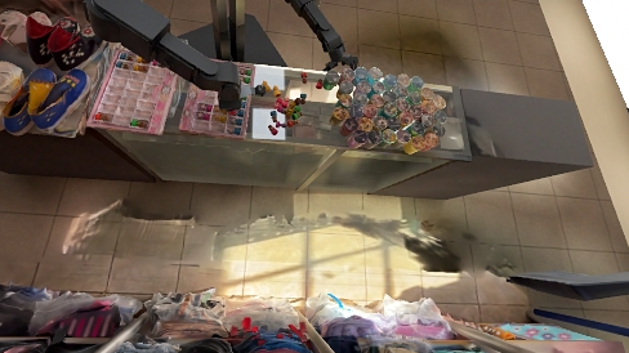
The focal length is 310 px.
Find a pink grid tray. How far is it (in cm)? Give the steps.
Position in the image: (125, 93)
Edges: (100, 86), (170, 106)
Size in pixels = sqrt((170 - 100)**2 + (106 - 86)**2) = 73 px
True size ~ 23.0 cm
Depth = focal length * true size / size in pixels = 310 * 23.0 / 73 = 97.7 cm
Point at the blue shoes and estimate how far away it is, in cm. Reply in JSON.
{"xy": [48, 112], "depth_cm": 87.2}
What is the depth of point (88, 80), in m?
0.992
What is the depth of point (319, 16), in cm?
127.9
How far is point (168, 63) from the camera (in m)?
0.758
